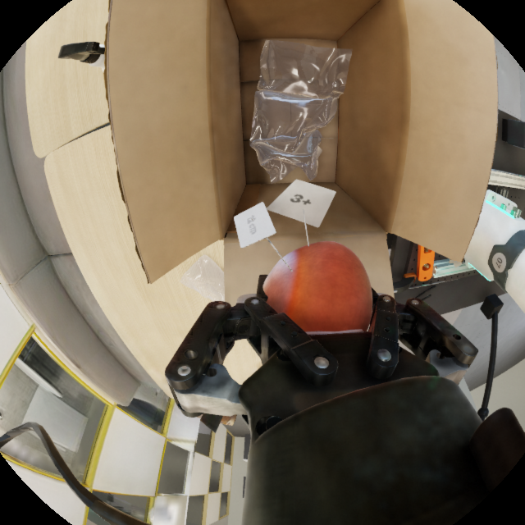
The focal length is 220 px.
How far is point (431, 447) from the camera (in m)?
0.021
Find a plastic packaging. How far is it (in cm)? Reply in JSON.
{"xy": [304, 88], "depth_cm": 31.0}
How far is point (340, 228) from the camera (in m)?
0.262
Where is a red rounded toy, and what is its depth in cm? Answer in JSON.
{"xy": [321, 303], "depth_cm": 11.1}
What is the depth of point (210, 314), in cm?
10.7
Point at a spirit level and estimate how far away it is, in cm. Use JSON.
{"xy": [427, 259], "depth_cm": 38.5}
